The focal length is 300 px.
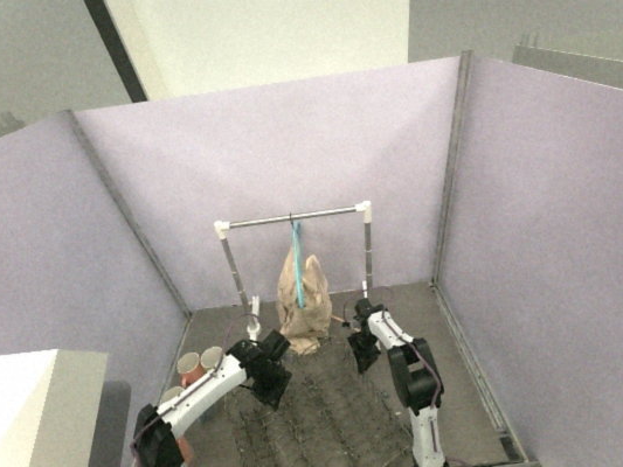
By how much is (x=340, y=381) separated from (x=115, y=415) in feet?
3.556

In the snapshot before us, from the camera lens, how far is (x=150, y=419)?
0.641m

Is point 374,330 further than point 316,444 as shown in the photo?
No

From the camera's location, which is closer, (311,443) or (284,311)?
(311,443)

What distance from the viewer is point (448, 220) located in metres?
1.203

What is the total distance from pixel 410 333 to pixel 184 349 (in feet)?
3.105

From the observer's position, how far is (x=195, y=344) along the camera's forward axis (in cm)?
131.9

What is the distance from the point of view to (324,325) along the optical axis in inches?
46.37

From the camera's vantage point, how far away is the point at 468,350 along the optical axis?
115.0cm

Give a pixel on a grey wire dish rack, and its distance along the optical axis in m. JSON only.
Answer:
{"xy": [383, 394], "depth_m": 0.945}

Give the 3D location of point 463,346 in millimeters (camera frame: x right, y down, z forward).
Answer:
(601, 447, 1157)

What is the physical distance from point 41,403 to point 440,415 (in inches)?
44.01

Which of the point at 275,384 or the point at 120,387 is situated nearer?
the point at 120,387

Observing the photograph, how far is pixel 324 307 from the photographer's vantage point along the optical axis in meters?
1.089

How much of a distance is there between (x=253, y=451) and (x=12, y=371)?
105.9 centimetres

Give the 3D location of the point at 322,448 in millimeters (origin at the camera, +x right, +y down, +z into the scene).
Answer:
(37, 667, 928)

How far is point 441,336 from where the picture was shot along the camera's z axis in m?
1.157

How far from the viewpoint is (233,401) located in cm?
109.6
